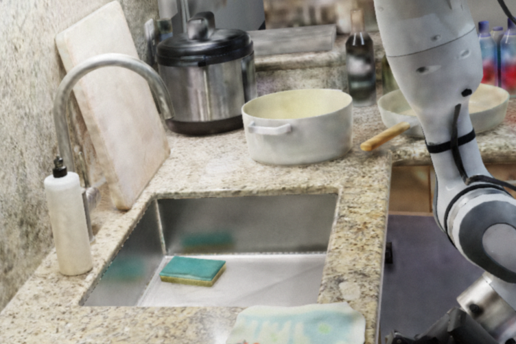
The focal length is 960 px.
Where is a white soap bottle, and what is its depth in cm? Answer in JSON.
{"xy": [73, 212], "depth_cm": 166.5}
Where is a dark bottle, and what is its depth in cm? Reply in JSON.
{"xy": [357, 54], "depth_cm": 239.0}
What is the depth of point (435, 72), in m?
1.152
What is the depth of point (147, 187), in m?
2.087
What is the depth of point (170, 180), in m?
2.113
